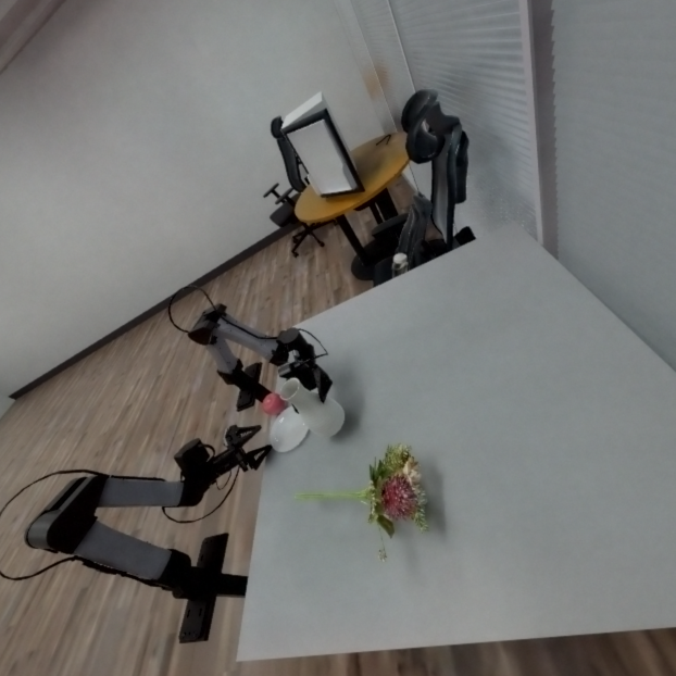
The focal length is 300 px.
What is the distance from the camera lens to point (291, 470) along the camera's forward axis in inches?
34.15

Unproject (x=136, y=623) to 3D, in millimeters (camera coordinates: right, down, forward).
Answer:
(-1097, 1565, 1710)

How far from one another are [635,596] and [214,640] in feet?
5.784

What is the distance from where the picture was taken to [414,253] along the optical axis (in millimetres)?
1419

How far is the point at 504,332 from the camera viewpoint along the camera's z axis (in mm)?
771

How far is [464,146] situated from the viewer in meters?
1.038

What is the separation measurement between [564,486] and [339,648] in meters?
0.516

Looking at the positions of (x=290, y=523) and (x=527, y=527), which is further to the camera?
(x=290, y=523)

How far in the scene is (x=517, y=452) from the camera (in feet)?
1.940

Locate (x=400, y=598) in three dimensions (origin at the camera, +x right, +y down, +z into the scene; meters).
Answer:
(0.120, 0.489, 0.555)

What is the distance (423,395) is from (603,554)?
43.3 cm

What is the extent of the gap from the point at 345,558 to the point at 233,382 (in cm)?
70.7

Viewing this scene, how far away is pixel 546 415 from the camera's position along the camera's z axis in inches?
23.75

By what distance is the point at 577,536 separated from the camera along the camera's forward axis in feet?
1.558

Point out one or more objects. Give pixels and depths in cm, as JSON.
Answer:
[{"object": "black backpack", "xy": [424, 252], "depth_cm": 136.0}, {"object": "white vase", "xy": [324, 417], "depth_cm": 76.5}, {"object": "black office chair", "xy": [454, 189], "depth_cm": 102.6}]

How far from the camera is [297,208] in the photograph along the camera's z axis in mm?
2348

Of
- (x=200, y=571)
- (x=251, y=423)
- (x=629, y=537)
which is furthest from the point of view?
(x=251, y=423)

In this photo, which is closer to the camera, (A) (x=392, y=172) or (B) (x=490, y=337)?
(B) (x=490, y=337)
